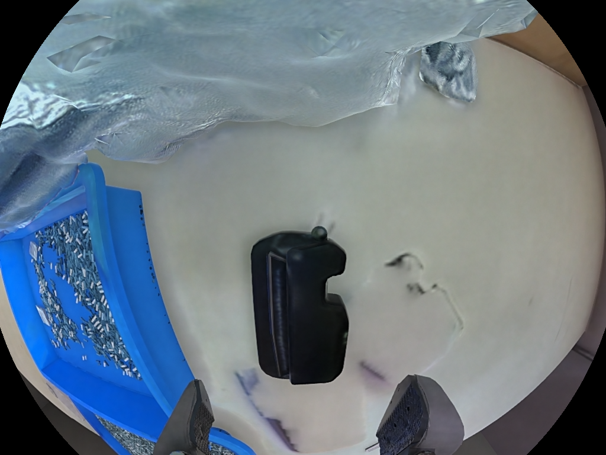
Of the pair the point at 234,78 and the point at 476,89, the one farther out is the point at 476,89.
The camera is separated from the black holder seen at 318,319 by 12 cm.
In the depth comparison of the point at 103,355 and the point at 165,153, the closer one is the point at 165,153.
